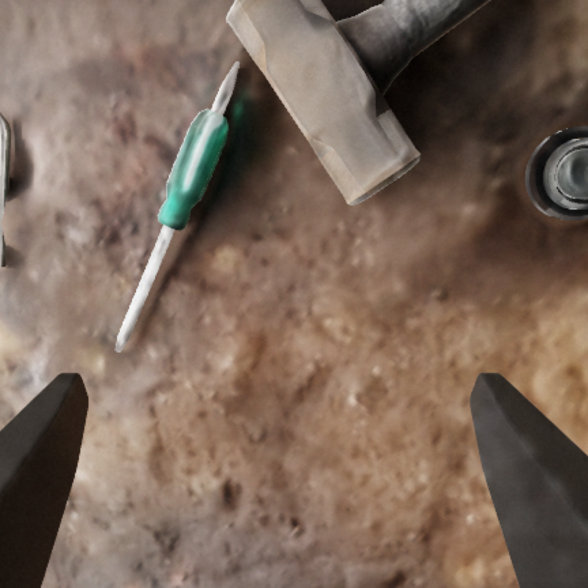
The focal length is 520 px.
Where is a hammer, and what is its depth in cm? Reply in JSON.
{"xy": [354, 64], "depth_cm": 21.8}
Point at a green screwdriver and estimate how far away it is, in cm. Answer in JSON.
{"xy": [185, 196], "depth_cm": 26.1}
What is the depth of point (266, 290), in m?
0.283
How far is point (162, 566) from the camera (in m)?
0.328
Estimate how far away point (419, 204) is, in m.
0.260
